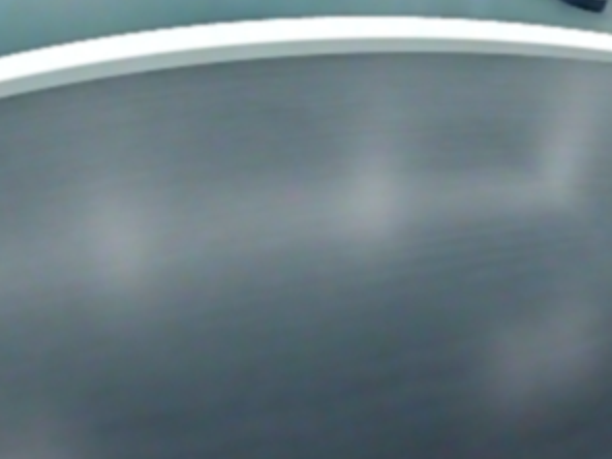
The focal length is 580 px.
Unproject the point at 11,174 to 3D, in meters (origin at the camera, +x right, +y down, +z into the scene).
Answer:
(-0.141, -0.031, 0.256)

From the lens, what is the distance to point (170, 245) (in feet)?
0.719

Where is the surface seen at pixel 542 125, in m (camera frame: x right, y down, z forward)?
(0.146, -0.068, 0.338)

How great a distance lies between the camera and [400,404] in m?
0.168

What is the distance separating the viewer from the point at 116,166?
0.263 m

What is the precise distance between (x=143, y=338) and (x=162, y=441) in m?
0.041

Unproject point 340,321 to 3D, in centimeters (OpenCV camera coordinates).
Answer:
(1.2, 3.1, 19.3)

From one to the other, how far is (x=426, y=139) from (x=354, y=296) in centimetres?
13.1

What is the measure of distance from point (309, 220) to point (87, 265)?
90mm

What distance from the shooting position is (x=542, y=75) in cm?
41.2

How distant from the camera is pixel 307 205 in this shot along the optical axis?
0.245 metres

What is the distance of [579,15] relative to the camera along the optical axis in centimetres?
56.8

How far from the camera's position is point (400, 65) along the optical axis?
1.274 feet

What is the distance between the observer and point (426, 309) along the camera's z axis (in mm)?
202

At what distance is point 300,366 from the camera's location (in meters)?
0.177
